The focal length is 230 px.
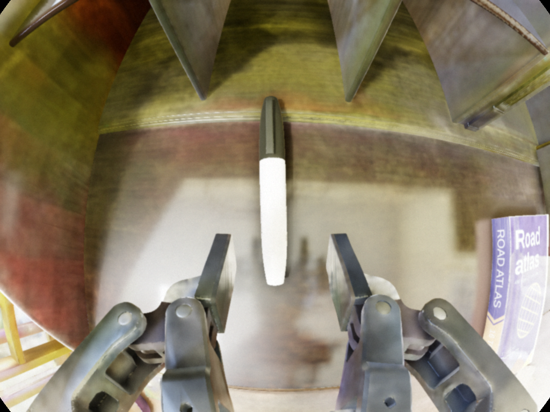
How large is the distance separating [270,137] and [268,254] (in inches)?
3.02

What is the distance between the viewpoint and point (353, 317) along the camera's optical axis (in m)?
0.066

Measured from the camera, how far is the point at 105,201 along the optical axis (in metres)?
0.170

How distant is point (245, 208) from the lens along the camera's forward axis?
167mm

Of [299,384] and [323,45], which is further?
[323,45]

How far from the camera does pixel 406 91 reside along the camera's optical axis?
17.7 centimetres

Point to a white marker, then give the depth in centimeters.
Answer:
(276, 248), 14.6 centimeters

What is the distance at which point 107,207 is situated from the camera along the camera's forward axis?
0.169 metres

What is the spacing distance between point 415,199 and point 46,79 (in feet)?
1.047

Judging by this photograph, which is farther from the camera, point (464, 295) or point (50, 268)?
point (464, 295)

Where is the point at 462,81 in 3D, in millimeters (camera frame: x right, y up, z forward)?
(178, 118, 146)

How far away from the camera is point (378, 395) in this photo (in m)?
0.033

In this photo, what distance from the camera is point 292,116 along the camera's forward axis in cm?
17.4

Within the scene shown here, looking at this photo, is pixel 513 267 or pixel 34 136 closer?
pixel 34 136

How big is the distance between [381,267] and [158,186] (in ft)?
0.613

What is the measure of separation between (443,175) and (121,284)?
30.0cm

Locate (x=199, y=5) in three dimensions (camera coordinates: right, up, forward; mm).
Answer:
(-57, 152, 121)

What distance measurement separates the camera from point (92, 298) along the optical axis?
0.157 meters
